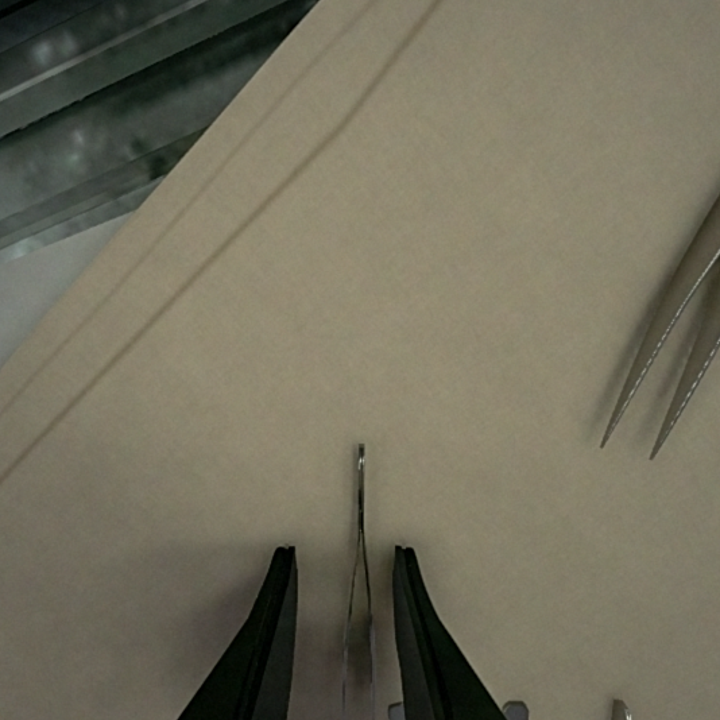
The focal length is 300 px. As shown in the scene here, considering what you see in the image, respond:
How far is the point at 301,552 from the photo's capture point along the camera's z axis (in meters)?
0.113

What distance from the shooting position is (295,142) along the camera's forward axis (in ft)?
0.279

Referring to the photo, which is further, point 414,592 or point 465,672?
point 414,592

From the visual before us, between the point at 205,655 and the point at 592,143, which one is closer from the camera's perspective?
the point at 592,143

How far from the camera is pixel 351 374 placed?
10.0cm

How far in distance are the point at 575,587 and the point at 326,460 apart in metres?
0.111

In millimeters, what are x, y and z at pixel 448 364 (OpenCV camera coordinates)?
(29, 2, 101)

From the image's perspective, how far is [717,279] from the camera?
0.316 ft

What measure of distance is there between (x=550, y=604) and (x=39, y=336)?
8.15 inches

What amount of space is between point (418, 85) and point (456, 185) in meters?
0.027

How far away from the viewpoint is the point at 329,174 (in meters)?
0.088

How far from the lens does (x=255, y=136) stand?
8.3 cm

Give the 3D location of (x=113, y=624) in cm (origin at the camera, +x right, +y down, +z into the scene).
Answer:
(-10.3, 11.1, 11.8)

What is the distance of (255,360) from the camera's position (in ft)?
0.322

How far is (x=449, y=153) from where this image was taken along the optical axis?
0.089 m

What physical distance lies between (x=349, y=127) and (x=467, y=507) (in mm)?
128

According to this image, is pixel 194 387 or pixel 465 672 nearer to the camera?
pixel 465 672
